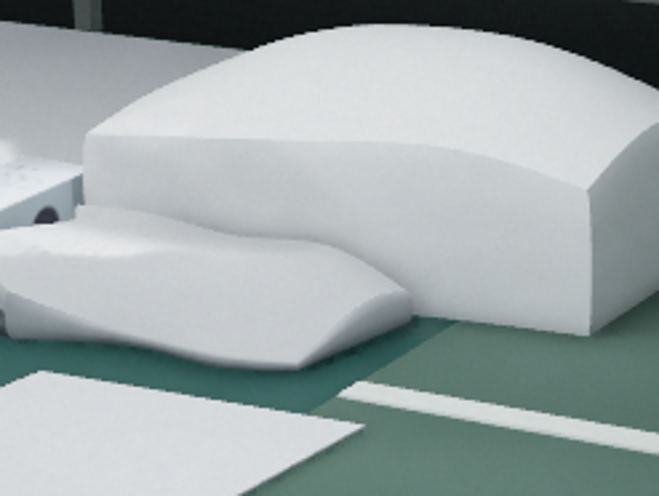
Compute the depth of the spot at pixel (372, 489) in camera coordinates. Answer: The distance from the camera to the spot at pixel (372, 489) comes out to 2.02 m.
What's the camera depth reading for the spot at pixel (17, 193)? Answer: The depth of the spot at pixel (17, 193) is 2.42 m.
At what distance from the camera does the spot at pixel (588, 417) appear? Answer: The z-distance from the camera to the spot at pixel (588, 417) is 2.13 m.
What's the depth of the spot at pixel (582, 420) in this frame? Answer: The spot at pixel (582, 420) appears at a camera distance of 2.13 m.
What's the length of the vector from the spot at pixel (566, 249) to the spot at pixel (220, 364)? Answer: The actual distance between the spot at pixel (566, 249) and the spot at pixel (220, 364) is close to 0.26 m.
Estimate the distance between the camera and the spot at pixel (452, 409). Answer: The camera sees the spot at pixel (452, 409) at a depth of 2.15 m.
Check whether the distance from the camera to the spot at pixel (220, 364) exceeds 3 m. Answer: No.
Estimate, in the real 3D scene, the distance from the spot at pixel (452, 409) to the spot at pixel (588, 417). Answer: In the real scene, the spot at pixel (452, 409) and the spot at pixel (588, 417) are separated by 0.09 m, point to point.
